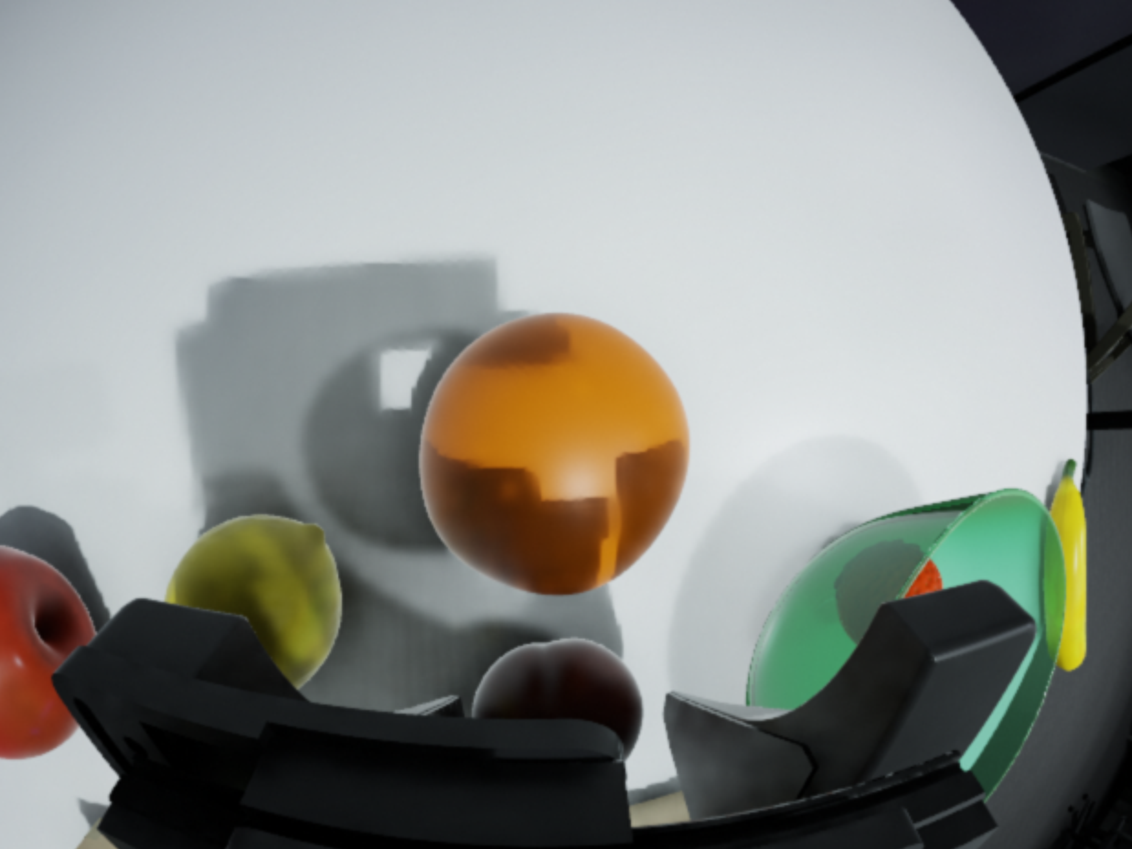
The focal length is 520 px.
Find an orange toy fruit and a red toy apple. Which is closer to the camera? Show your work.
Orange toy fruit: at (597, 418), depth ≈ 10.8 cm
Red toy apple: at (15, 632), depth ≈ 8.0 cm
Depths: 8.0 < 10.8
Closer to the camera: red toy apple
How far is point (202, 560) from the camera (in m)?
0.109
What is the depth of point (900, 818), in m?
0.023
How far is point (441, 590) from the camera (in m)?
0.164
